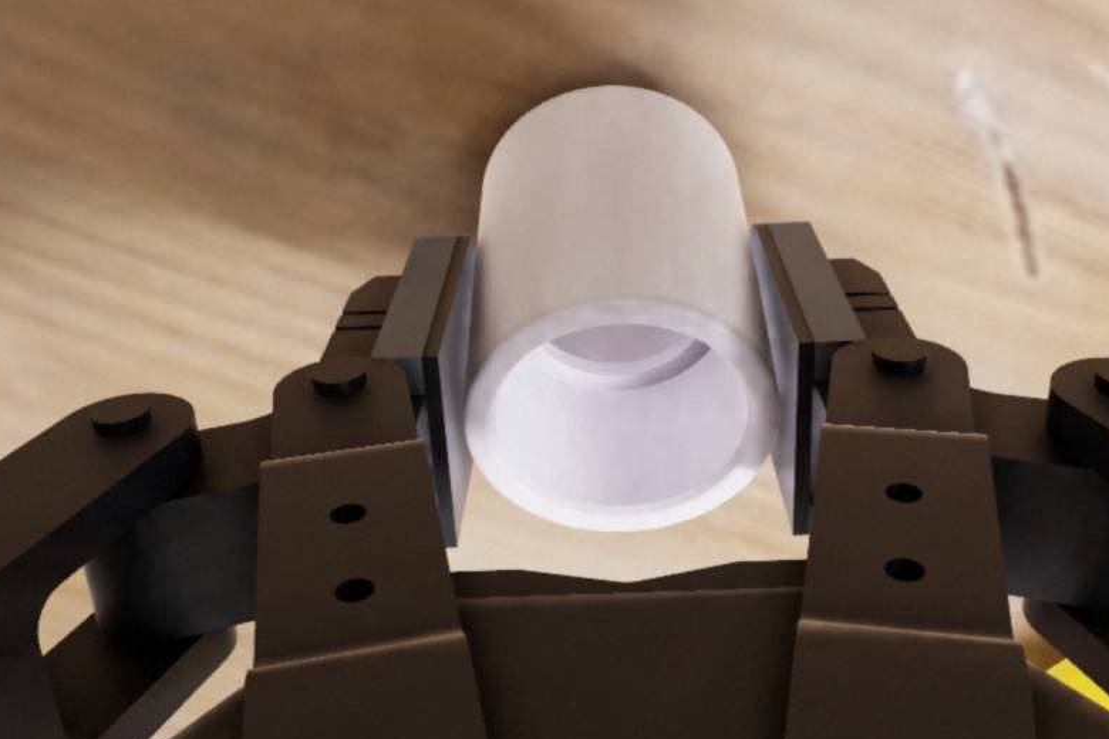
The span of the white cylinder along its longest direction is 2 inches.
